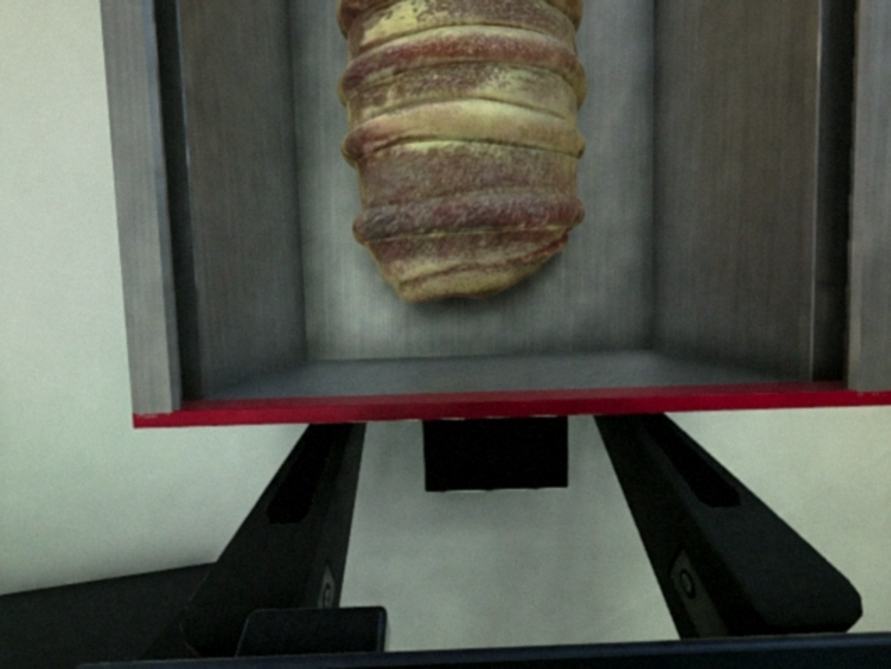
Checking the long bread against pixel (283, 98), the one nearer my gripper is the long bread.
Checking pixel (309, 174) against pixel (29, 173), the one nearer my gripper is pixel (309, 174).
